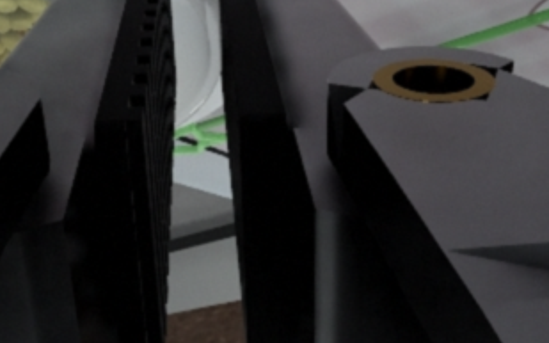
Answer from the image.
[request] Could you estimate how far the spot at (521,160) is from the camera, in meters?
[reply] That's 0.034m.
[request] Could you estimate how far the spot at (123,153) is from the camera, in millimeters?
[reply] It's about 53mm away.
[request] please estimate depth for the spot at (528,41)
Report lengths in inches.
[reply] Its depth is about 13.1in.
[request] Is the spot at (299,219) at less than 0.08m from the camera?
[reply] Yes.
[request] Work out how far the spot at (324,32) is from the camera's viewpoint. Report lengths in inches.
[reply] The camera is 2.6in from the spot at (324,32).
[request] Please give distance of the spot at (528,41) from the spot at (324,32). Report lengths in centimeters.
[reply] 28.8cm
